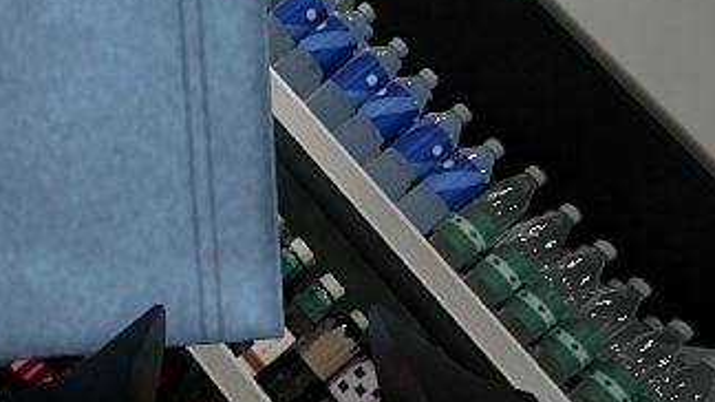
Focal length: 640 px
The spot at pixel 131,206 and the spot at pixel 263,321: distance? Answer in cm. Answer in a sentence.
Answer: It's about 4.0 cm.
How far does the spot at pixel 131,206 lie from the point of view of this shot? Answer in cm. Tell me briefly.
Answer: About 13.7 cm.
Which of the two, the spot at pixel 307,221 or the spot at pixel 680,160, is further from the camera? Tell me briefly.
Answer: The spot at pixel 307,221, by depth.
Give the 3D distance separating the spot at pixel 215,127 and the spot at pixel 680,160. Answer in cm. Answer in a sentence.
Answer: It comes to 85.0 cm.
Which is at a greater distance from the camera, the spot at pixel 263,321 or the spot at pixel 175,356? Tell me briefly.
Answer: The spot at pixel 175,356, by depth.
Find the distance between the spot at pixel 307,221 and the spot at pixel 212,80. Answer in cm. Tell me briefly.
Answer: 128.3 cm or so.
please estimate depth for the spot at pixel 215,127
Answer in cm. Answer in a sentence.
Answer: I'd estimate 14.0 cm.
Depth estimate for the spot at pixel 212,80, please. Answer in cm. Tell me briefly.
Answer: Approximately 14.0 cm.
